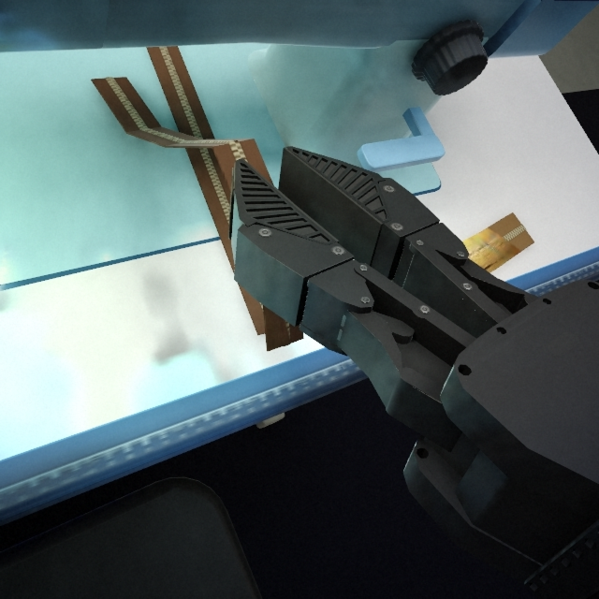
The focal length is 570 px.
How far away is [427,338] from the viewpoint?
190 mm

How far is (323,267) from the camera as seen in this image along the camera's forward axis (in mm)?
201

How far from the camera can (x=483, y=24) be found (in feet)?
1.070

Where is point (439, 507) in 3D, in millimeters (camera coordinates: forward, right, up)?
(174, 43, -64)

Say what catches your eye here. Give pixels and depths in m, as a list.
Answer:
- black ribbed knob (443, 51): 0.314 m
- brown zipper strip (134, 105): 0.363 m

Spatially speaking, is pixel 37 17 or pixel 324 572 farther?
pixel 324 572

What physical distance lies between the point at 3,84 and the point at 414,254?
278mm

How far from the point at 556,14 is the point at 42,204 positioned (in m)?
0.317

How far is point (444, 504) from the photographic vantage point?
172 mm

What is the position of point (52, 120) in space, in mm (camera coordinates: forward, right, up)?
(346, -150, 109)

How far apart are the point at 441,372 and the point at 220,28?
0.558ft

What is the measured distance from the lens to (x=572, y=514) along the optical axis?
0.143 m

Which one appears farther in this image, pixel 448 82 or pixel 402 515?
pixel 402 515

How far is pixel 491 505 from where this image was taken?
15.6 centimetres

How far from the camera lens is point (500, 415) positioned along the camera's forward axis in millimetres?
144

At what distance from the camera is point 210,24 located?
9.38 inches

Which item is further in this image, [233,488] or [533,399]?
[233,488]

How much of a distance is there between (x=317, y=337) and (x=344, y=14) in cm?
16.0
